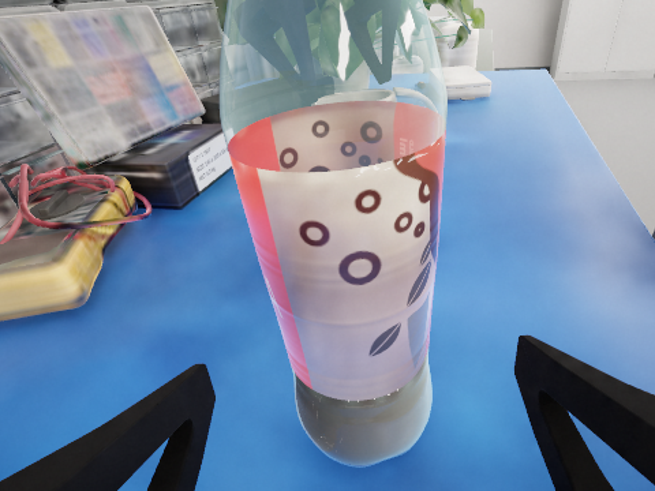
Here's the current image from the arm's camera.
the yellow multimeter at (x=63, y=276) distance from viewpoint: 10.9 in
camera-nearest of the bottle at (x=348, y=184) and the white flat box at (x=471, y=78): the bottle
straight-line distance the white flat box at (x=471, y=78) to the yellow multimeter at (x=63, y=276): 27.9 in
the point at (x=178, y=400)/the clear organizer case at (x=109, y=100) closer to camera: the point at (x=178, y=400)
more distant of the point at (x=352, y=288) / the green potted plant at (x=467, y=8): the green potted plant at (x=467, y=8)
the point at (x=40, y=483) depth estimate: 2.5 in
estimated depth of the point at (x=180, y=153): 16.3 in
the point at (x=309, y=333) z-depth: 4.9 in
